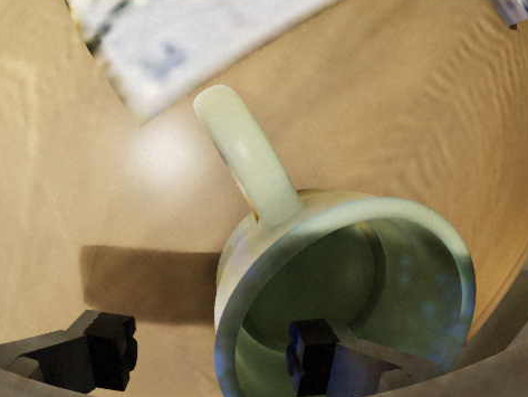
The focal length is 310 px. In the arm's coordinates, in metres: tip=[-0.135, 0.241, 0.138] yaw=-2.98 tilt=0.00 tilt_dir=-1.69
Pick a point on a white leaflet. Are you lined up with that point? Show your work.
White leaflet: at (141, 7)
Spot straight below the gripper: (215, 264)
Offset right in the picture ≈ -0.049 m
Offset up in the picture ≈ 0.146 m
Picture right, in the arm's axes = (cos(yaw), sin(yaw)) = (cos(-2.98), sin(-2.98)) = (-0.987, -0.161)
Picture up, in the arm's axes = (-sin(yaw), cos(yaw)) = (0.161, -0.987)
Move = offset right × picture right + offset up × picture up = -0.049 × (-0.987, -0.161) + 0.146 × (0.161, -0.987) = (0.072, -0.136) m
Goal = tip + move = (-0.135, 0.241) + (0.072, -0.136) = (-0.063, 0.105) m
Length of the move = √(0.072² + (-0.136)²) = 0.154 m
Lined up (within 0.02 m)? 0.154 ≥ 0.02, so no
